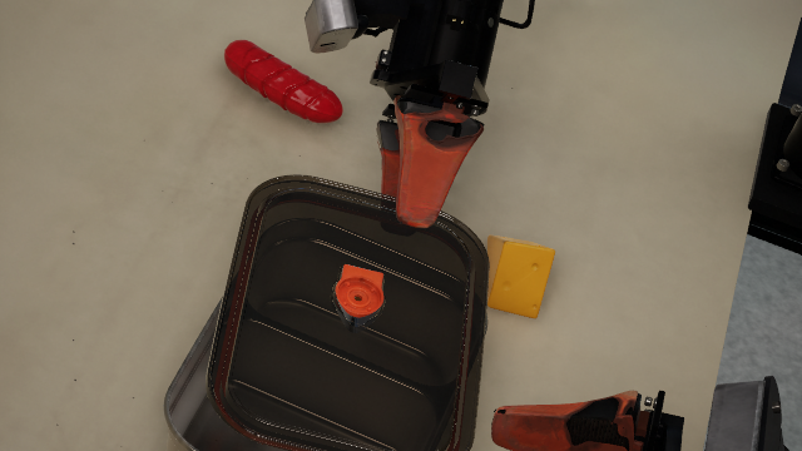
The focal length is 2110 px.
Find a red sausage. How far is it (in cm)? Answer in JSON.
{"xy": [293, 95], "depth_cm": 146.1}
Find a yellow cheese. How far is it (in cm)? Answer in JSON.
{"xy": [515, 278], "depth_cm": 138.0}
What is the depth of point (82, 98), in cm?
143.4
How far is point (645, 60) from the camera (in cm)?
164.1
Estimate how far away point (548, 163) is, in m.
1.516
